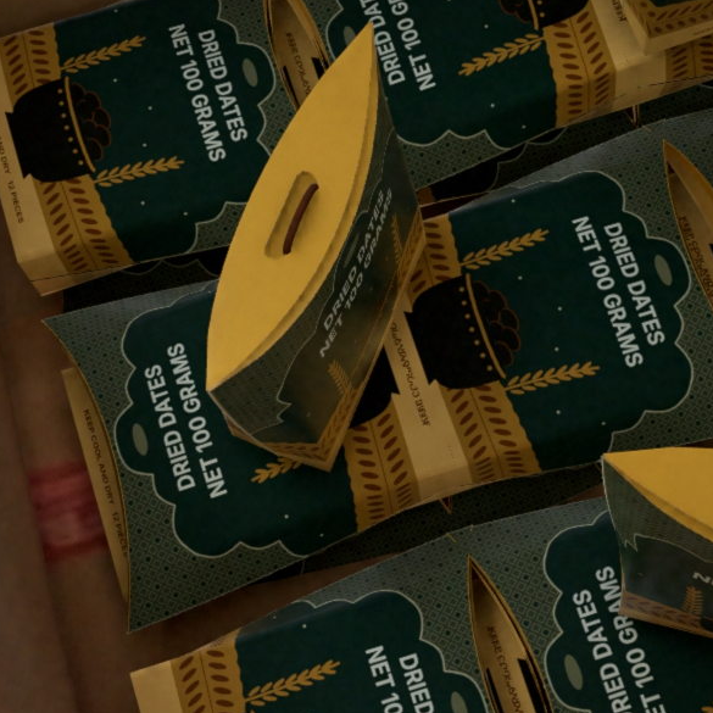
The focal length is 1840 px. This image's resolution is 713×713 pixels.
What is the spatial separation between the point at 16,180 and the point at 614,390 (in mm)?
272

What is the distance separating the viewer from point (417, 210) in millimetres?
736

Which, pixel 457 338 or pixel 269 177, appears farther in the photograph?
pixel 457 338

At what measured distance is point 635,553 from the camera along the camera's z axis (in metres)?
0.639

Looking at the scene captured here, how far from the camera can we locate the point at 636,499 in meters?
0.599

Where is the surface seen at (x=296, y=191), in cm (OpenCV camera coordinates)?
(-2.1, -5.8, 64.4)

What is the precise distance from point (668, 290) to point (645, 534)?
172 mm

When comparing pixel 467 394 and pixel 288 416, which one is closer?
pixel 288 416

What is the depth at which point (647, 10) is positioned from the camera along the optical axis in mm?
745

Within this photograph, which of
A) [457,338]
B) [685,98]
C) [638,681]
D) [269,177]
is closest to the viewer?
[269,177]

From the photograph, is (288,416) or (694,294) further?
(694,294)

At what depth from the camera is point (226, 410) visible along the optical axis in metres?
0.635

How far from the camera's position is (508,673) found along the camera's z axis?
75.4 cm

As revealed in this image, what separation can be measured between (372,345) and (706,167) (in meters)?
0.168

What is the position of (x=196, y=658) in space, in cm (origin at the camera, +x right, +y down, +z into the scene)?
(-6.3, 11.9, 72.7)

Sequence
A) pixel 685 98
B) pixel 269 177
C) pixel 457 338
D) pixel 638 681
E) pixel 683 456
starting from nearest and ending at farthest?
pixel 683 456
pixel 269 177
pixel 638 681
pixel 457 338
pixel 685 98

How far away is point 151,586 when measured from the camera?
2.465 ft

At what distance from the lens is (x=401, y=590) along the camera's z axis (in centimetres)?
73.7

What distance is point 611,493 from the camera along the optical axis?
2.036 ft

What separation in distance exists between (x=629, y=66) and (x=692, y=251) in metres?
0.085

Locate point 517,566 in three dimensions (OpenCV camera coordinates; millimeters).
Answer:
(64, 84, 737)

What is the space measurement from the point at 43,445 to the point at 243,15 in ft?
0.699

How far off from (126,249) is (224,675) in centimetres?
19.2
